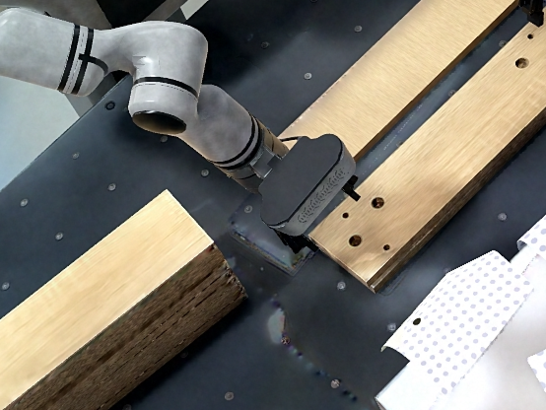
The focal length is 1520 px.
Operator: Say which is nearer to the lens: the spot at [22, 31] or the spot at [438, 60].
Robot: For the spot at [22, 31] versus the spot at [438, 60], closer to the camera is the spot at [22, 31].
Operator: Distance from the spot at [478, 394] to the drilled light wood panel @ [486, 100]?
Robot: In the real scene, the drilled light wood panel @ [486, 100] and the spot at [478, 394] are separated by 0.4 m, point to point.
Operator: What's the z-distance of the drilled light wood panel @ [486, 100] from the camera?
Robot: The depth of the drilled light wood panel @ [486, 100] is 1.6 m.
Operator: Straight-line distance, the spot at [33, 1] to the spot at [22, 31]?
Robot: The estimated distance from the spot at [22, 31] to the spot at [33, 1] is 0.4 m.
